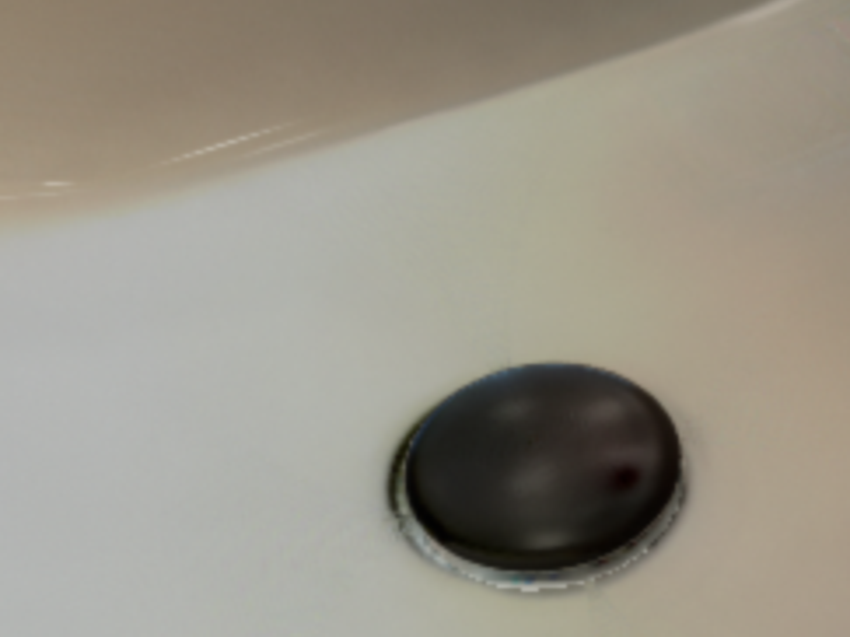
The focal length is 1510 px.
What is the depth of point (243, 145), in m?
0.495
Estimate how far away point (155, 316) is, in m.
0.449
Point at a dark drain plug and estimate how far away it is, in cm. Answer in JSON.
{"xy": [568, 446], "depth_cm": 36.6}
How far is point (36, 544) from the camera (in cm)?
38.2
